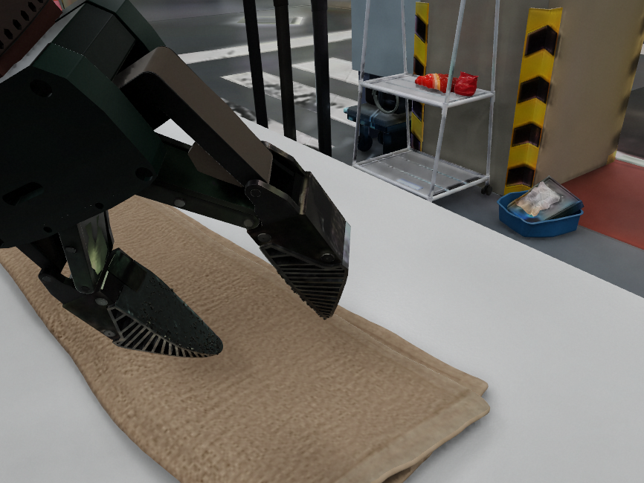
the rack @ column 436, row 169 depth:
2.143 metres.
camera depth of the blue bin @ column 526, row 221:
2.018 metres.
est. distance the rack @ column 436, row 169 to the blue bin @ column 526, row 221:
0.413 metres.
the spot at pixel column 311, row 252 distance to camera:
0.207 metres.
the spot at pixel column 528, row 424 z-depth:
0.301 metres.
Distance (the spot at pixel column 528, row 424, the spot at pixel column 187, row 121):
0.255 metres.
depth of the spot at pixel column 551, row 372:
0.336 metres.
